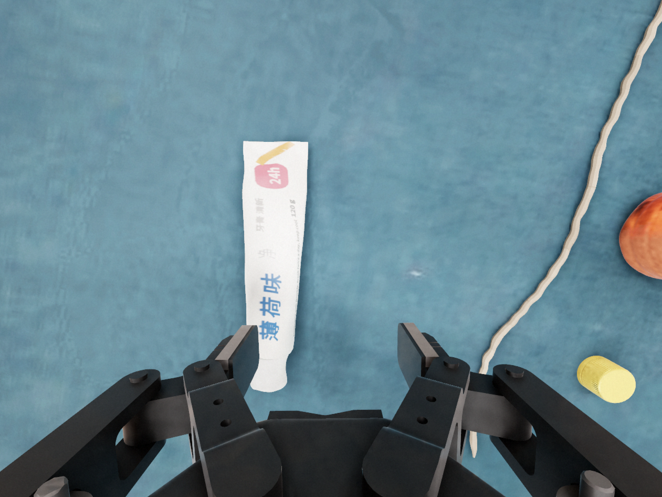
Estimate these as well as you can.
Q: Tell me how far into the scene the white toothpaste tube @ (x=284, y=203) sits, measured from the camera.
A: I'd estimate 21.7 centimetres.
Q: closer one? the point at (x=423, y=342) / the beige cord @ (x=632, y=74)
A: The point at (x=423, y=342) sits closer.
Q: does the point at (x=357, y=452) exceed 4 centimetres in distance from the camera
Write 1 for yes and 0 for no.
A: 1
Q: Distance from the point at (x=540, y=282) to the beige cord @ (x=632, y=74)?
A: Best guess: 16.2 centimetres.
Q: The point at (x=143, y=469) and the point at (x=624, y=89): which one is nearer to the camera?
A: The point at (x=143, y=469) is nearer the lens.
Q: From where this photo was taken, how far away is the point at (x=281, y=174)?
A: Around 21.9 centimetres.
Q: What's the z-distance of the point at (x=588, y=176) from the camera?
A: Depth: 22.4 centimetres.
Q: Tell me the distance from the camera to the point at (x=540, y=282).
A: It's 23.6 centimetres away.
